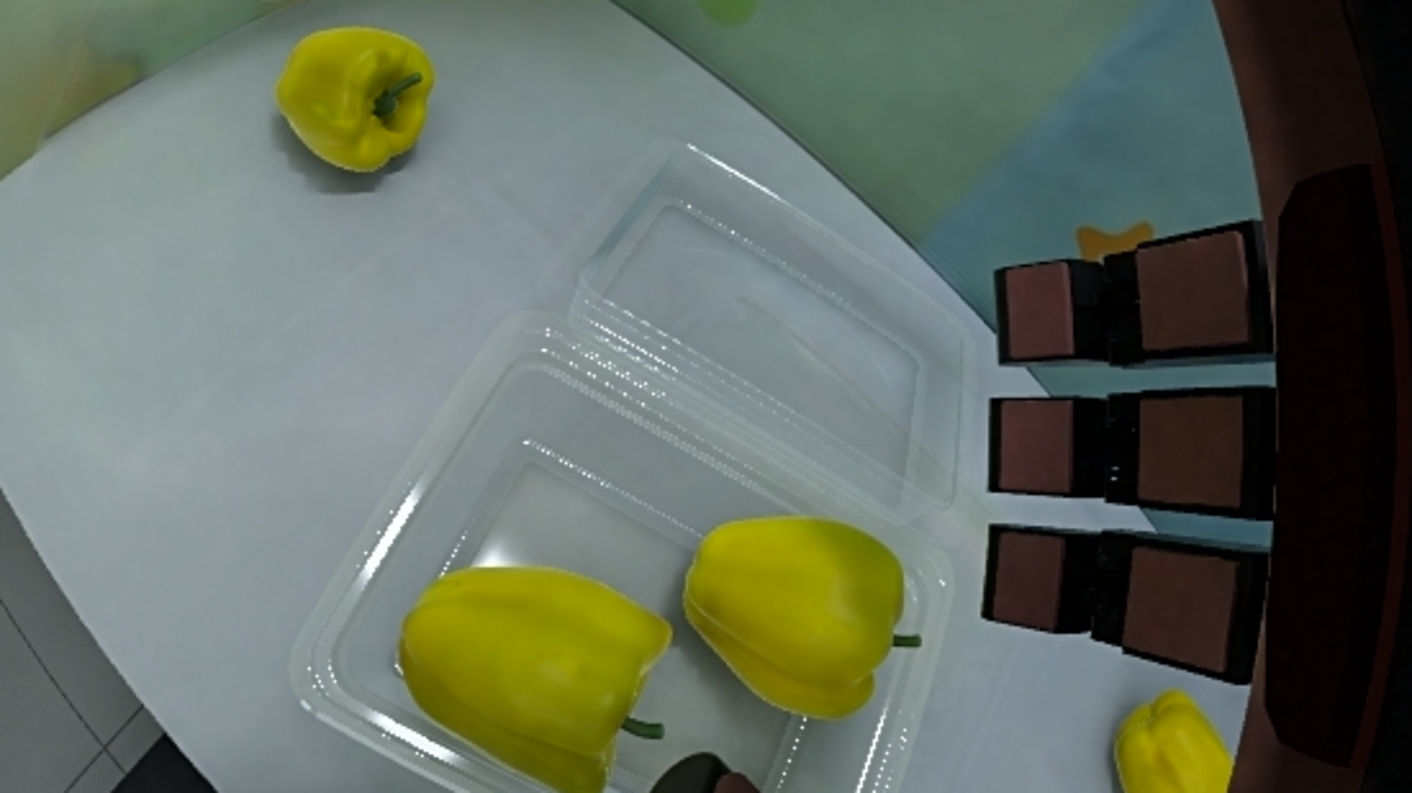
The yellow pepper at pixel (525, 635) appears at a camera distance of twenty-one centimetres.
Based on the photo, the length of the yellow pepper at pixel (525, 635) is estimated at ten centimetres.
